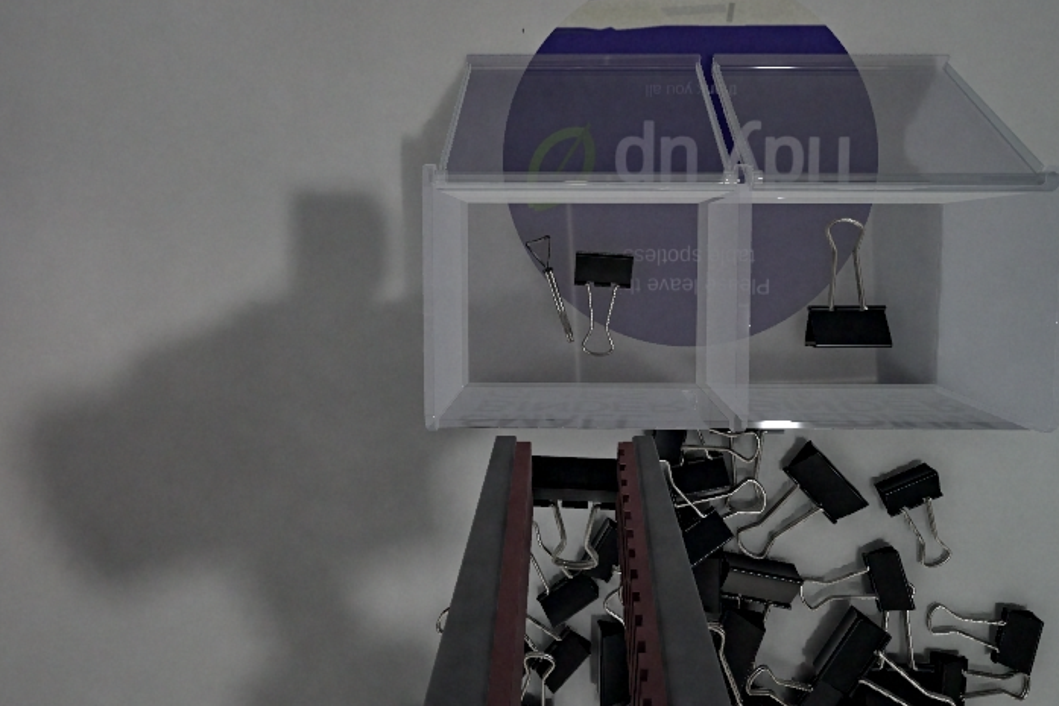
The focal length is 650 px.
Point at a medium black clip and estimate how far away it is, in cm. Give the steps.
Position in the image: (818, 475)
Opposite edges: (750, 555), (840, 471)
Size in pixels = √((840 - 750)² + (555 - 471)²) = 123 px
Actual size ≈ 4.3 cm
Distance = focal length · actual size / size in pixels = 650 · 4.3 / 123 = 22.7 cm
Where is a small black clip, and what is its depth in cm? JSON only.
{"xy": [564, 603], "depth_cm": 22.3}
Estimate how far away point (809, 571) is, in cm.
22.9
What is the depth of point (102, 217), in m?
0.224
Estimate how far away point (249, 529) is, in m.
0.230
